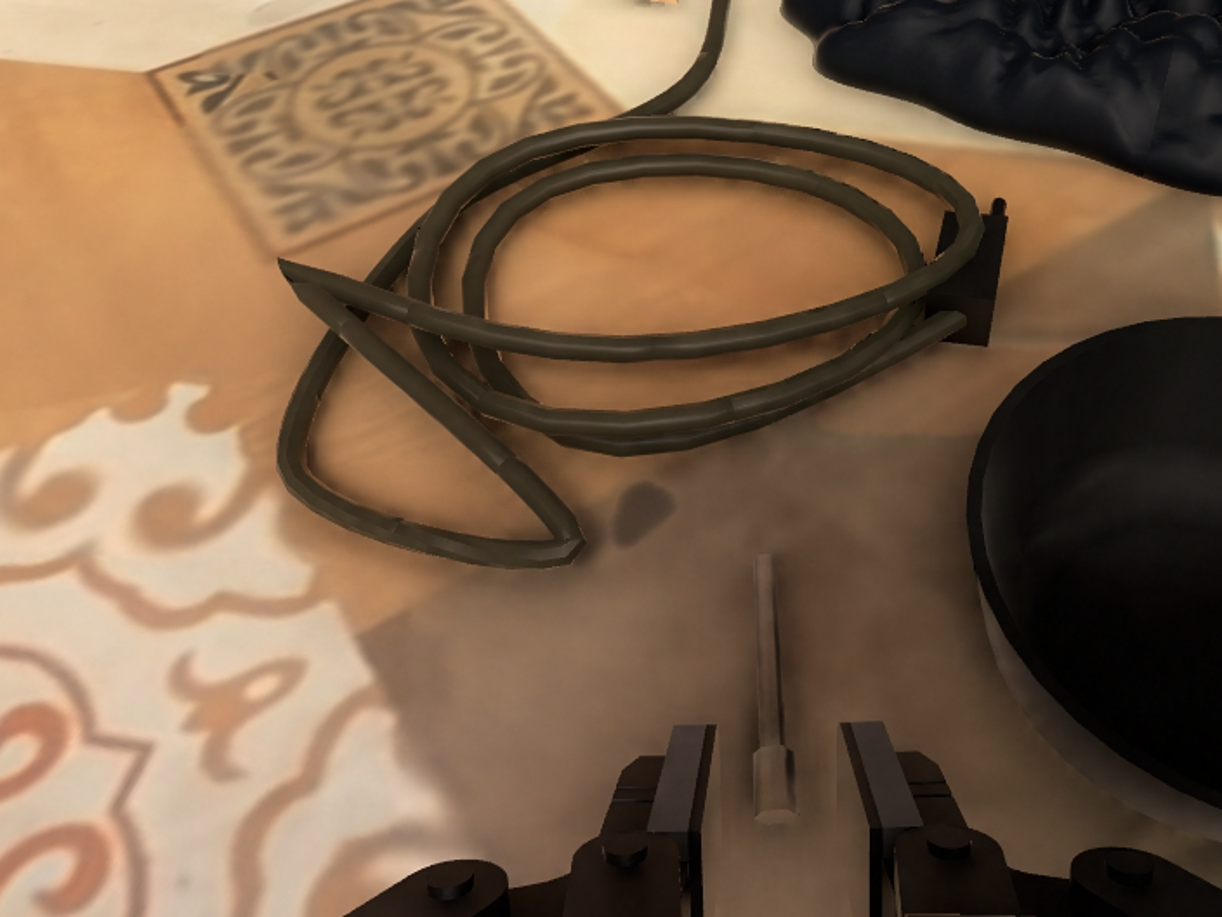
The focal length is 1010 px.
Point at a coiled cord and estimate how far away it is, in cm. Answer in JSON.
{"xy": [965, 311], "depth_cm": 23.9}
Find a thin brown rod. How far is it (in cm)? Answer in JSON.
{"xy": [776, 806], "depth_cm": 17.7}
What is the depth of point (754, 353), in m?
0.25
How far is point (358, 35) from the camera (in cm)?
33.0
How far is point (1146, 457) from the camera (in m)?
0.21
